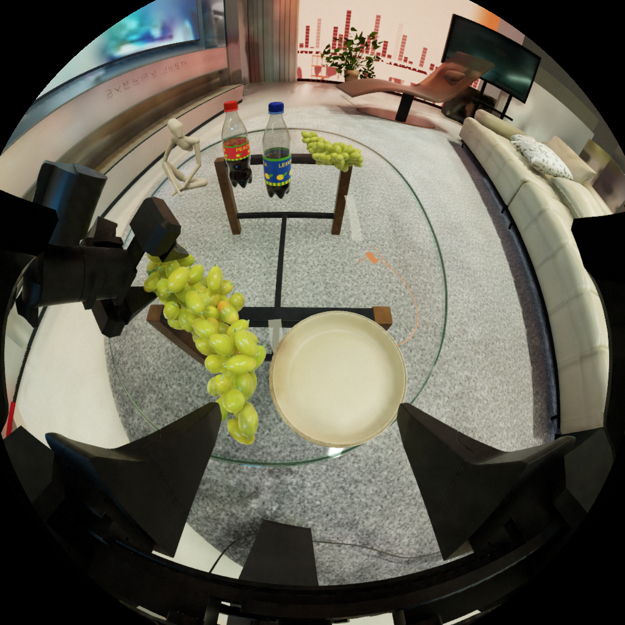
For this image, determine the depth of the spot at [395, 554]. 449 mm
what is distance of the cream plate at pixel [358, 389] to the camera 333 mm
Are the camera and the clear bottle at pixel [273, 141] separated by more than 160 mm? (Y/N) Y
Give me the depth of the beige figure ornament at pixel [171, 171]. 489 mm
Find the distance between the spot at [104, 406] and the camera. 610 mm
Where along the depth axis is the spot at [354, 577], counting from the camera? 411 mm
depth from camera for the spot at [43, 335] 687 mm
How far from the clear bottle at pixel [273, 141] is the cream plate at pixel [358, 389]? 471 mm
